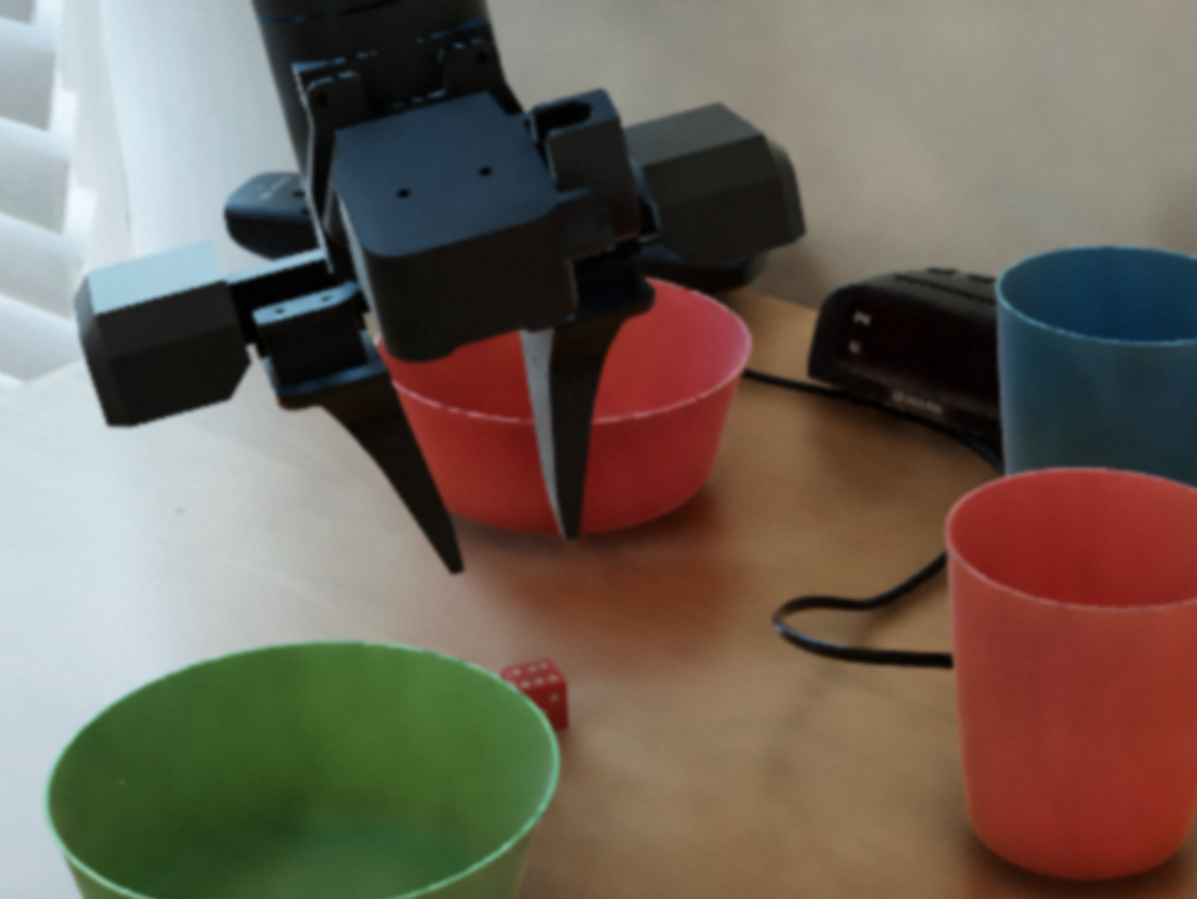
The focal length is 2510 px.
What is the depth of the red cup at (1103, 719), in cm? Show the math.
Physical size ≈ 10.6 cm
Endpoints: (1103, 467), (1103, 879)
Size in pixels = 879 − 467 = 412 px
Depth = focal length × physical size ÷ size in pixels = 2510 × 10.6 ÷ 412 = 64.6 cm
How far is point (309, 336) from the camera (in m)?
0.64
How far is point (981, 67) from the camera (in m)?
0.88
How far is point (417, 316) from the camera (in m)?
0.58
